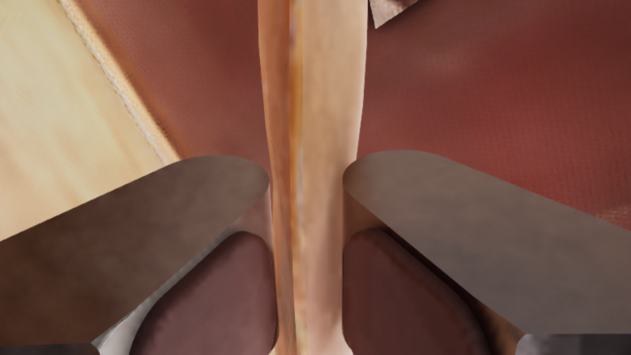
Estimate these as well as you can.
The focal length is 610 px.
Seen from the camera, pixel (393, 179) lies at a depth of 10 cm.
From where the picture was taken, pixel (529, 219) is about 9 cm away.
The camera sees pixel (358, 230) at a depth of 9 cm.
